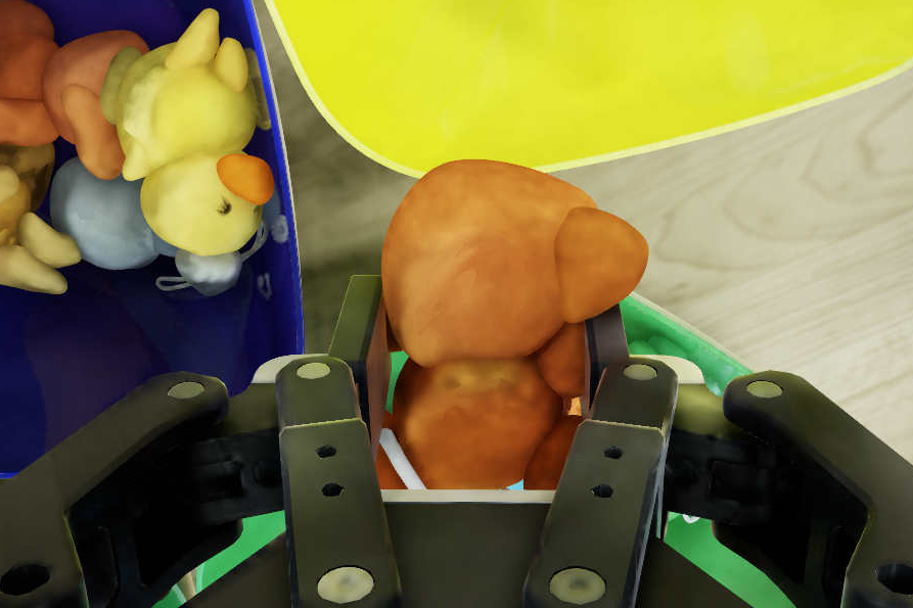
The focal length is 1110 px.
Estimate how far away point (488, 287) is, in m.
0.190
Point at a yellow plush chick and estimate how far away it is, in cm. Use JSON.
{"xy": [189, 161], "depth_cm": 33.6}
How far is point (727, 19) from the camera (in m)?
0.339
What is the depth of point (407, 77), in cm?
33.7
